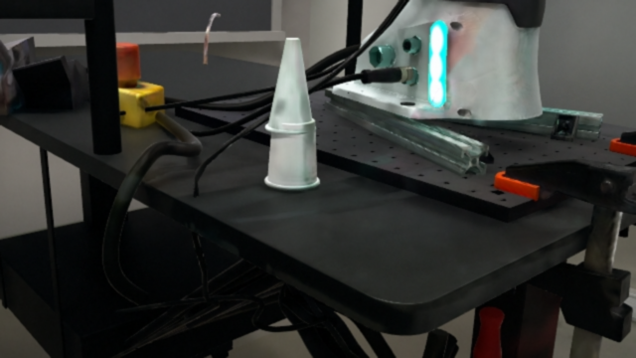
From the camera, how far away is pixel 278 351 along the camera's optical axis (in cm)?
173.9

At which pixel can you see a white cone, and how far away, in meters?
(291, 83), 0.478 meters

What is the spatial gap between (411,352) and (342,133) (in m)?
1.260

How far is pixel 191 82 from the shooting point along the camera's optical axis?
1038 mm

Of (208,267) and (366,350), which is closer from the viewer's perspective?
(208,267)

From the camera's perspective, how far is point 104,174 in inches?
21.92

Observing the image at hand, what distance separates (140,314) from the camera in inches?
38.92

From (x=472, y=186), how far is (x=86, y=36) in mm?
356

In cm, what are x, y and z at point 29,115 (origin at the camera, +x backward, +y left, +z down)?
(-73.5, 33.9, -7.4)

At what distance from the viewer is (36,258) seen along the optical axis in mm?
1177

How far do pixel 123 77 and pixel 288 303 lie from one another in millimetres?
318

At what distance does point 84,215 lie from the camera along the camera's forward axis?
134.6 centimetres

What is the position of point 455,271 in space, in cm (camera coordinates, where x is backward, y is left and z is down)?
(-36.1, -7.9, 5.4)

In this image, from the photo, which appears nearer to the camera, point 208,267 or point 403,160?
point 403,160

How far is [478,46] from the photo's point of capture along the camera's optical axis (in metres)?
0.568

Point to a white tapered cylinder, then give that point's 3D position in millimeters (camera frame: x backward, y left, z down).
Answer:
[290,157], at (-486, 21, -17)

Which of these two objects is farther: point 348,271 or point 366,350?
point 366,350

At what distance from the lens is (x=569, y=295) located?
1.498ft

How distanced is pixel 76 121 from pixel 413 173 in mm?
411
